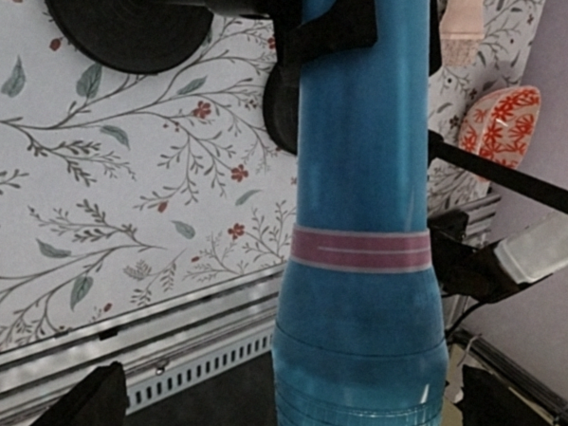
**Question:** pointing line of jaws within 46 mm of the spot at (x=255, y=159)
True or false?
**Answer:** False

**Question:** Tell me whether the black stand near (x=146, y=20) sits left of the fingers. True or false?
**Answer:** True

**Question:** How far are the fingers' ends from the spot at (x=413, y=247)?
**Answer:** Around 46 mm, I'd say.

